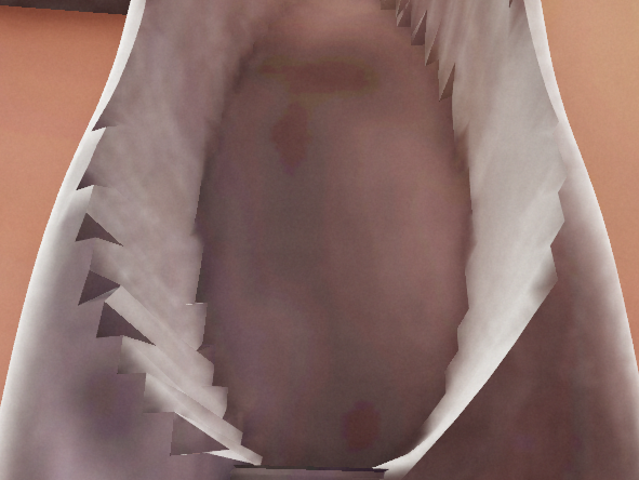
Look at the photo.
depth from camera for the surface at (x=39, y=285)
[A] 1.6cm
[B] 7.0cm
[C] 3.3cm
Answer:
[B]
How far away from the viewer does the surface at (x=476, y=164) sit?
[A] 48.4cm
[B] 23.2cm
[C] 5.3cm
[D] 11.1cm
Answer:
[D]
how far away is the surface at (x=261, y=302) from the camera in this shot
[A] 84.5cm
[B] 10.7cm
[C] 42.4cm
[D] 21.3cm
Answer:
[B]
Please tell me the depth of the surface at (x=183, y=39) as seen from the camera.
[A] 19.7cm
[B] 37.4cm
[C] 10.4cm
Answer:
[C]
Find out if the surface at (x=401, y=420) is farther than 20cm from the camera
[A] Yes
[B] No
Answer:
[B]
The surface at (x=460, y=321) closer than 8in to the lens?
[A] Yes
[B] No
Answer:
[A]
